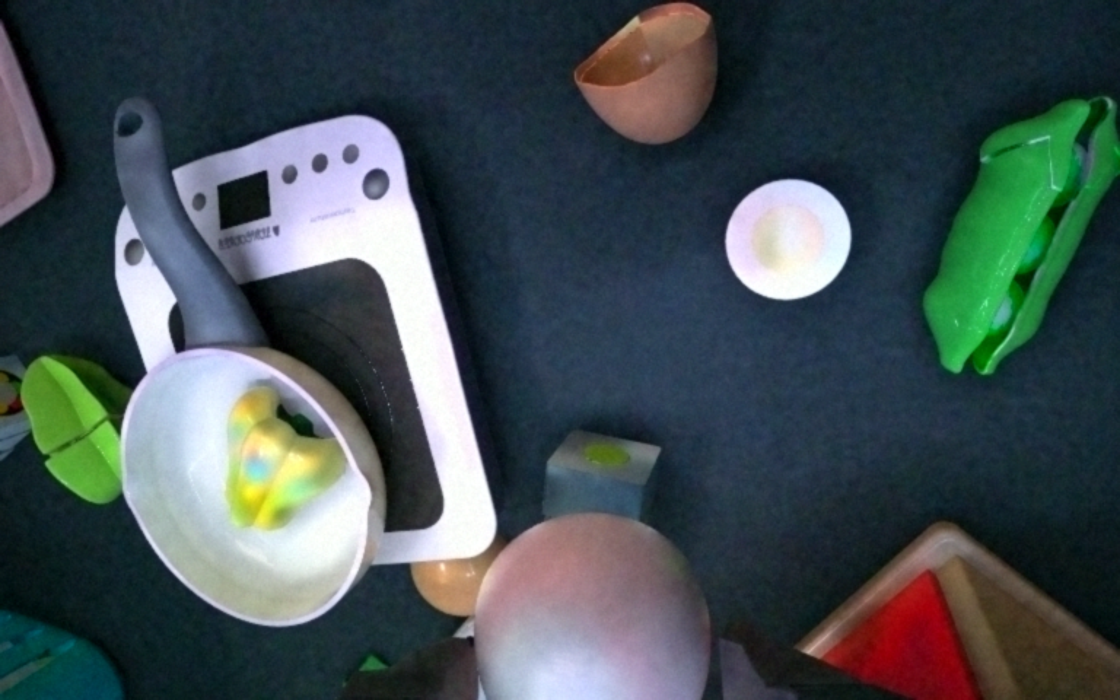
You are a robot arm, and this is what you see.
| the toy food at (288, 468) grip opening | 4 cm |
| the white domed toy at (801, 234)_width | 4 cm |
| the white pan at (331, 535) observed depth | 29 cm |
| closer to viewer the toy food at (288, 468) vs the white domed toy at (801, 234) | The white domed toy |
